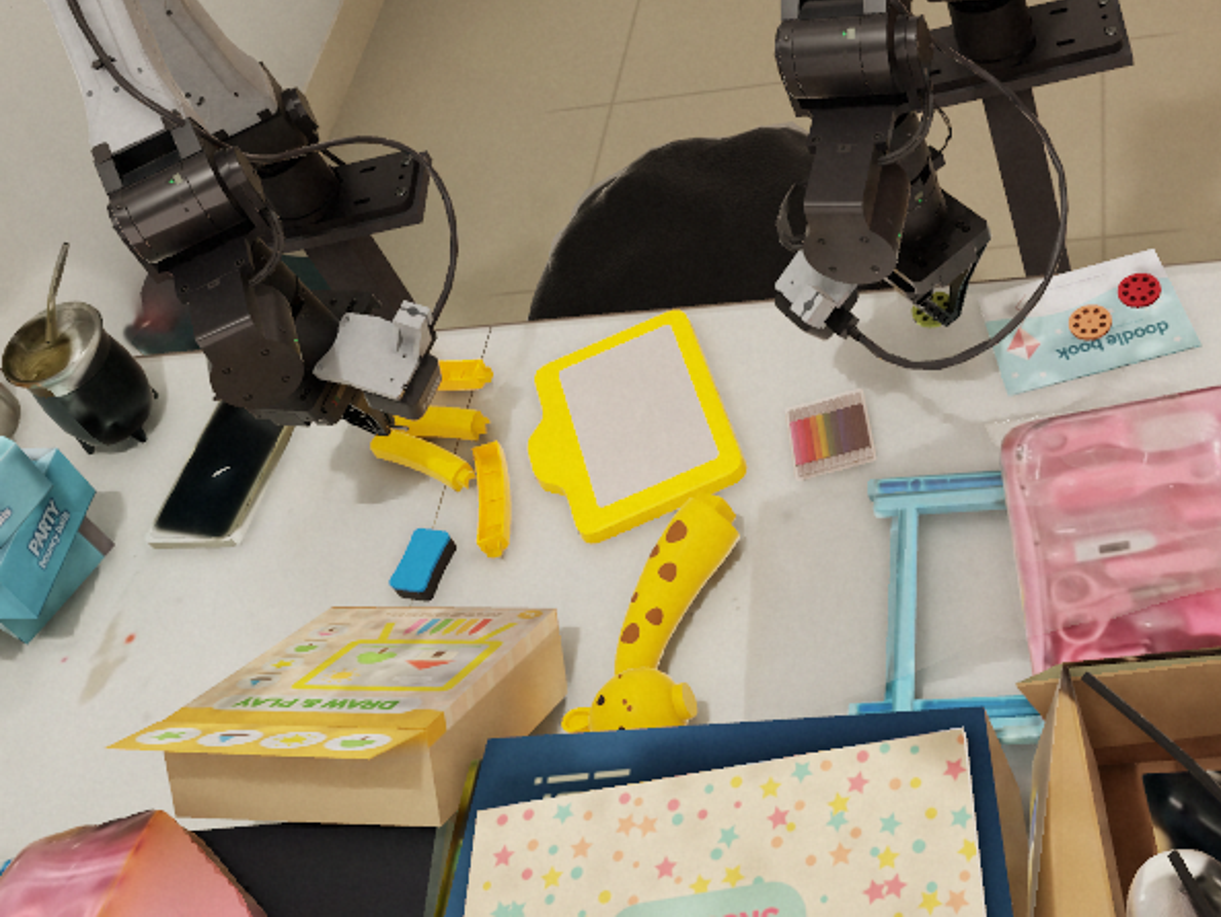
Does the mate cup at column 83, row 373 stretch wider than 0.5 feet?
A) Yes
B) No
B)
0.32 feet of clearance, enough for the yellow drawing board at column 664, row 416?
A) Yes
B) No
B)
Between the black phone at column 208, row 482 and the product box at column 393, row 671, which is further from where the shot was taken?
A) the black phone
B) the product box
A)
